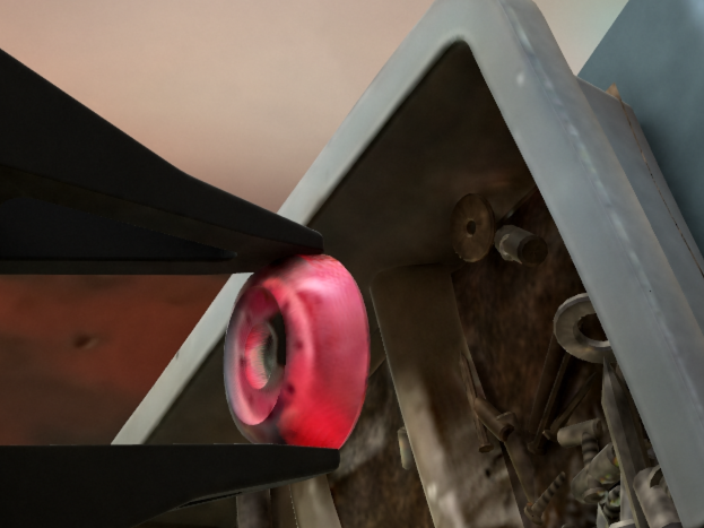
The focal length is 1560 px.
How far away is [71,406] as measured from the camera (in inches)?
21.39

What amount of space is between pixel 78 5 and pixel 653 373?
0.322m

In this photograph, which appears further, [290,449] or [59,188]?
[290,449]

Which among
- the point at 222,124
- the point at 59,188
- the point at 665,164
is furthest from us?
the point at 222,124

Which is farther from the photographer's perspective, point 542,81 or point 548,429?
point 548,429

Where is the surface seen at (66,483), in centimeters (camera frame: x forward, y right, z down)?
(22.0, -4.1, 3.1)

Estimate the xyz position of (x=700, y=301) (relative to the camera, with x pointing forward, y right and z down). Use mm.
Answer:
(264, 59, 6)

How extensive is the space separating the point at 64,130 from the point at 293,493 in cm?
15.0

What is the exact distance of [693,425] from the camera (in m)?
0.225

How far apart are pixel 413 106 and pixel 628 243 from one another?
0.065m

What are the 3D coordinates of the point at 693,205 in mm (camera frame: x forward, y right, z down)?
(281, 61, -11)

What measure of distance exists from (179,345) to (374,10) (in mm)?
144

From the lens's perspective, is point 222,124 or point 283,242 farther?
point 222,124

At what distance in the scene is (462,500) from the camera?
0.309 m

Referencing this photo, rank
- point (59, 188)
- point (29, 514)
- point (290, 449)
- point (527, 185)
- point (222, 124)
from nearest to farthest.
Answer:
point (29, 514), point (59, 188), point (290, 449), point (527, 185), point (222, 124)

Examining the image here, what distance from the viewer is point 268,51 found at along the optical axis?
531mm

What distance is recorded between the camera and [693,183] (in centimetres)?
28.2

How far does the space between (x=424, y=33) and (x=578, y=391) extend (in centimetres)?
7.3

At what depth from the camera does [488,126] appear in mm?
299

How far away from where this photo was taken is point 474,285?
12.79 inches

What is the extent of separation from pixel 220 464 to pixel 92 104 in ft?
0.865

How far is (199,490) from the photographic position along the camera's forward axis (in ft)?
0.784

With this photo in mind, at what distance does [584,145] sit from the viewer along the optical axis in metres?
0.253
